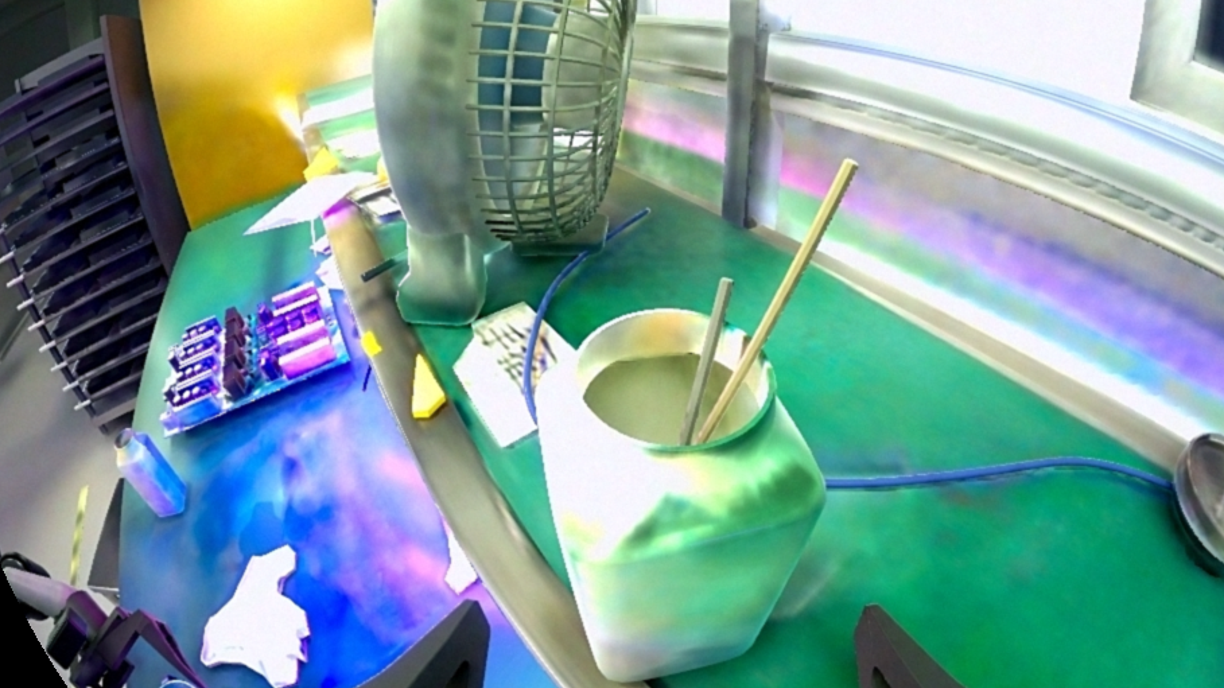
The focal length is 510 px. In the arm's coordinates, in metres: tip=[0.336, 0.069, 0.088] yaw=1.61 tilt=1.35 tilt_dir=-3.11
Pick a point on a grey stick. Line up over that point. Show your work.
Grey stick: pixel (700, 387)
Where the gripper would land: (672, 681)
Gap right in the picture ~ 0.006 m
Gap up in the picture ~ 0.036 m
Picture right, in the arm's axes = (cos(yaw), sin(yaw)) = (cos(1.61), sin(1.61)) = (-0.039, 0.999)
Picture up, in the arm's axes = (-sin(yaw), cos(yaw)) = (-0.999, -0.039)
Move = gap right * picture right + gap up * picture up = 0.006 * (-0.039, 0.999) + 0.036 * (-0.999, -0.039) = (-0.036, 0.005) m
New position = tip + move = (0.336, 0.069) + (-0.036, 0.005) = (0.300, 0.074) m
Distance to move = sqrt((-0.036)**2 + 0.005**2) = 0.036 m
Lined up before the move (within 0.02 m)? 0.036 >= 0.02, so no
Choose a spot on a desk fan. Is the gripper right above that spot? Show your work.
Desk fan: pixel (455, 104)
Where the gripper would land: (672, 681)
Gap right in the picture ~ -0.095 m
Gap up in the picture ~ 0.166 m
Picture right, in the arm's axes = (cos(yaw), sin(yaw)) = (cos(1.61), sin(1.61)) = (-0.039, 0.999)
Picture up, in the arm's axes = (-sin(yaw), cos(yaw)) = (-0.999, -0.039)
Move = gap right * picture right + gap up * picture up = -0.095 * (-0.039, 0.999) + 0.166 * (-0.999, -0.039) = (-0.162, -0.101) m
New position = tip + move = (0.336, 0.069) + (-0.162, -0.101) = (0.174, -0.032) m
Distance to move = sqrt((-0.162)**2 + (-0.101)**2) = 0.191 m
Lined up (within 0.02 m)? 0.191 >= 0.02, so no
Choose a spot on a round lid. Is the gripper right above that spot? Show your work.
Round lid: pixel (1221, 489)
Where the gripper would land: (672, 681)
Gap right in the picture ~ 0.251 m
Gap up in the picture ~ 0.014 m
Picture right, in the arm's axes = (cos(yaw), sin(yaw)) = (cos(1.61), sin(1.61)) = (-0.039, 0.999)
Picture up, in the arm's axes = (-sin(yaw), cos(yaw)) = (-0.999, -0.039)
Move = gap right * picture right + gap up * picture up = 0.251 * (-0.039, 0.999) + 0.014 * (-0.999, -0.039) = (-0.024, 0.250) m
New position = tip + move = (0.336, 0.069) + (-0.024, 0.250) = (0.312, 0.319) m
Distance to move = sqrt((-0.024)**2 + 0.250**2) = 0.251 m
Lined up (within 0.02 m)? 0.251 >= 0.02, so no
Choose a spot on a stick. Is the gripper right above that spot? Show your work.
Stick: pixel (762, 333)
Where the gripper would land: (672, 681)
Gap right in the picture ~ 0.017 m
Gap up in the picture ~ 0.031 m
Picture right, in the arm's axes = (cos(yaw), sin(yaw)) = (cos(1.61), sin(1.61)) = (-0.039, 0.999)
Picture up, in the arm's axes = (-sin(yaw), cos(yaw)) = (-0.999, -0.039)
Move = gap right * picture right + gap up * picture up = 0.017 * (-0.039, 0.999) + 0.031 * (-0.999, -0.039) = (-0.032, 0.016) m
New position = tip + move = (0.336, 0.069) + (-0.032, 0.016) = (0.304, 0.085) m
Distance to move = sqrt((-0.032)**2 + 0.016**2) = 0.036 m
Lined up (within 0.02 m)? 0.036 >= 0.02, so no
